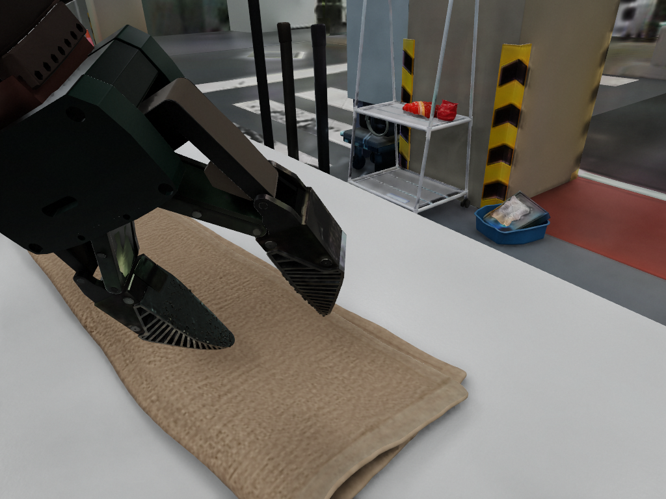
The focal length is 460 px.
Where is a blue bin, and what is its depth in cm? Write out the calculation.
Location: (500, 230)
Opposite edges: (484, 235), (544, 209)
Size in pixels = sqrt((544 - 484)^2 + (235 - 209)^2) = 65 px
True size ≈ 28.8 cm
Depth = focal length * true size / size in pixels = 460 * 28.8 / 65 = 203.8 cm
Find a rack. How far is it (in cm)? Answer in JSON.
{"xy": [421, 184], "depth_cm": 215.3}
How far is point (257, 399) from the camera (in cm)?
30.6
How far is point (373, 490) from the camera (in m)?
0.258
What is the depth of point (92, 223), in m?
0.175
